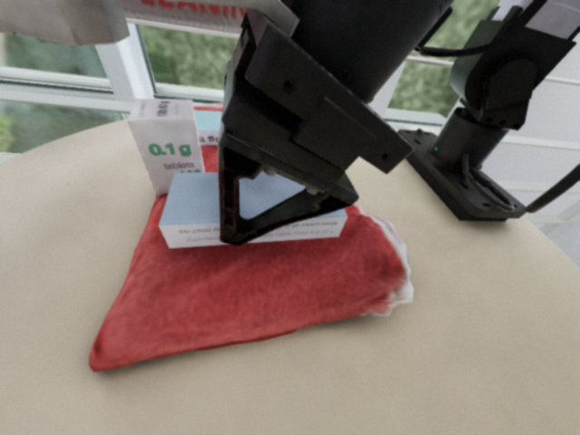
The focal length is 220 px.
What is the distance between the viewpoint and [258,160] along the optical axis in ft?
0.242

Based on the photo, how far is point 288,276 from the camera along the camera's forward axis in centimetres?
15.6

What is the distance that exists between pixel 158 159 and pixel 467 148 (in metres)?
0.329

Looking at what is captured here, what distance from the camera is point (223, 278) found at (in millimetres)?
143

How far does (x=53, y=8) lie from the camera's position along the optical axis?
0.062 meters

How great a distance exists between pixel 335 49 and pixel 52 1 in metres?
0.083

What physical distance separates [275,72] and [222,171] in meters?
0.038

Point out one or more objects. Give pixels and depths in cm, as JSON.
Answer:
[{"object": "small white box", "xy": [174, 123], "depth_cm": 15.5}]

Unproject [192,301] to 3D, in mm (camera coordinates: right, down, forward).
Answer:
(-59, 51, 132)

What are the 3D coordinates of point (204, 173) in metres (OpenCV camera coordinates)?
(-0.060, -0.031, 0.153)

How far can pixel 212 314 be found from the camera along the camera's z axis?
133 mm

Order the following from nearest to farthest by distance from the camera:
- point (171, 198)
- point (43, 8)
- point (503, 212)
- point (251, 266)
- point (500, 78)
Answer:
point (43, 8), point (171, 198), point (251, 266), point (500, 78), point (503, 212)

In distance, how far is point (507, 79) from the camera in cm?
20.0

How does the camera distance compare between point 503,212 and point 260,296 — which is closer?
point 260,296

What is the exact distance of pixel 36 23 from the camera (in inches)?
2.53

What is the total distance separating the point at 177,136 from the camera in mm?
161

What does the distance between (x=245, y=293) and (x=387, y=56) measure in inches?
5.55

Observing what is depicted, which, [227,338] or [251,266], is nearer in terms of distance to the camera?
[227,338]
